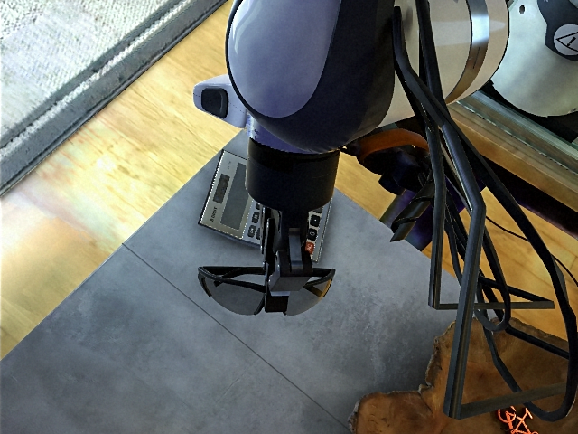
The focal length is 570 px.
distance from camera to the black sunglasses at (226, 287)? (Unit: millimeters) 543 mm
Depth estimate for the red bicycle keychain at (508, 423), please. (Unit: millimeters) 598 mm
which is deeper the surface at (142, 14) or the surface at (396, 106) the surface at (142, 14)
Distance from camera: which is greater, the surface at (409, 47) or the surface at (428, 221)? the surface at (428, 221)
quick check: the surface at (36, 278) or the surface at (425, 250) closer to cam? the surface at (36, 278)
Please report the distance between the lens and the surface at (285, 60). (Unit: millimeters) 262 mm
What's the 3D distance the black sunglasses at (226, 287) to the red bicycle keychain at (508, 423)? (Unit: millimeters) 330 mm
